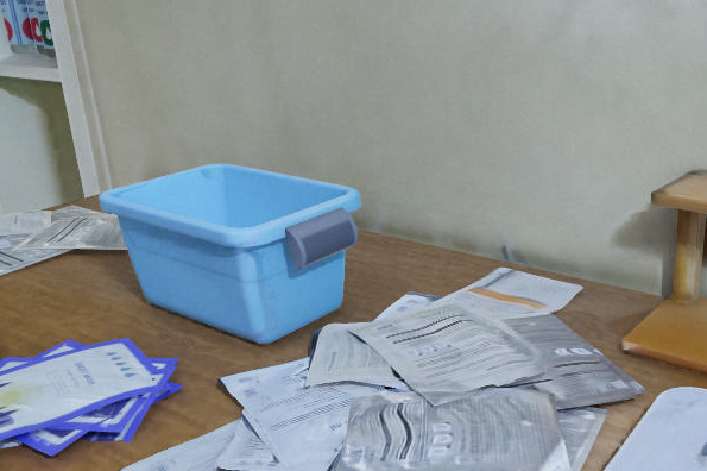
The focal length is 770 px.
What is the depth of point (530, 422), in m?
0.599
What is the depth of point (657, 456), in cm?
55.1
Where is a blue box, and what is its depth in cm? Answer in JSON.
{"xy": [201, 246], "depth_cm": 73.9}
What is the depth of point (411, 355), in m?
0.696
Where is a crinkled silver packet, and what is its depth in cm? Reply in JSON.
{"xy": [458, 434], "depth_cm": 58.0}
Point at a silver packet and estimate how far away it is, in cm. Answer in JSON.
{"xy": [446, 360], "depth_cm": 68.7}
